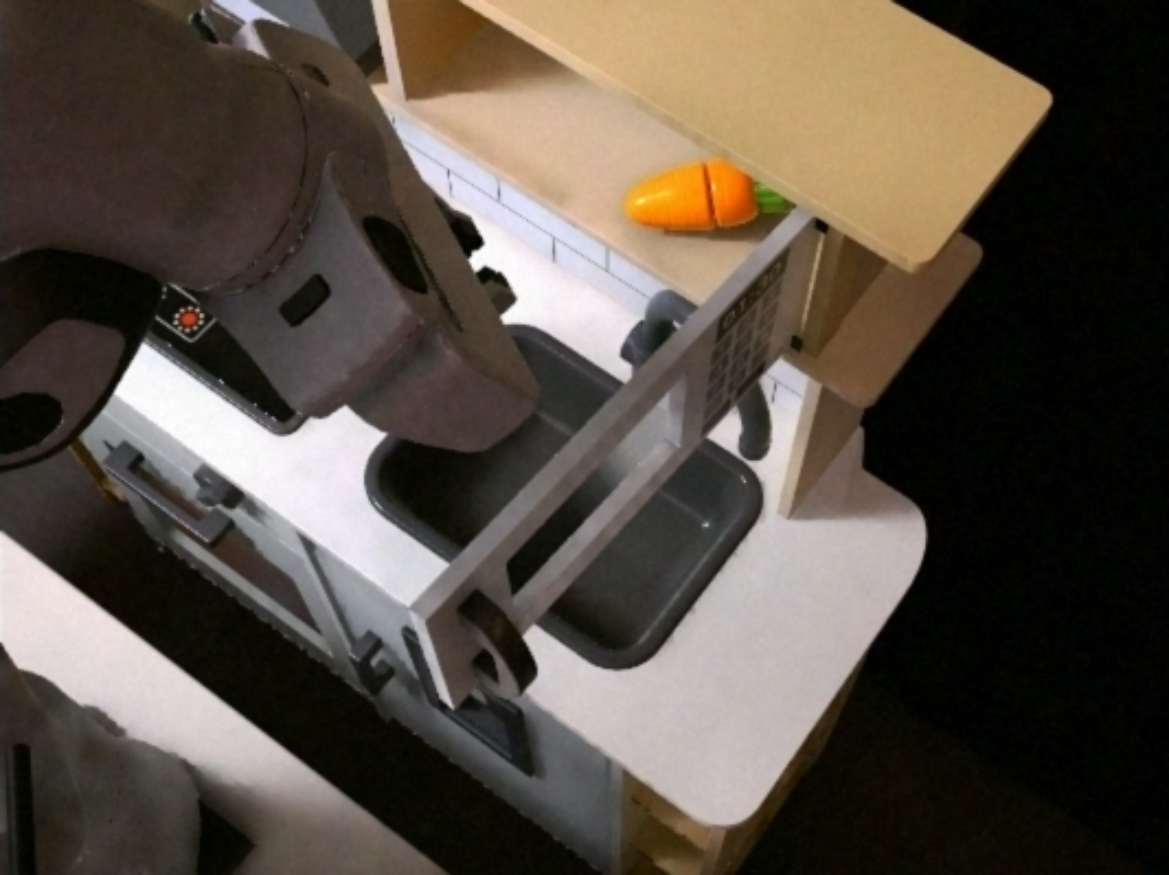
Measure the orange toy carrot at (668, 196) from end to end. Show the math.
True span ≈ 4.8 cm
Edge pixels: (627, 196), (712, 196)
Apparent span = 712 - 627 = 85 px
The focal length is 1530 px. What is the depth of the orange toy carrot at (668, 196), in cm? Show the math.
Depth = focal length * true span / apparent span = 1530 * 4.8 / 85 = 86.4 cm
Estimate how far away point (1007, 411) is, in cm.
172.6
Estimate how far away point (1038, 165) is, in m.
1.881
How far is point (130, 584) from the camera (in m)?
1.590
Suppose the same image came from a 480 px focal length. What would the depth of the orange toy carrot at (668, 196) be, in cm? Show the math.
Depth = focal length * true span / apparent span = 480 * 4.8 / 85 = 27.1 cm
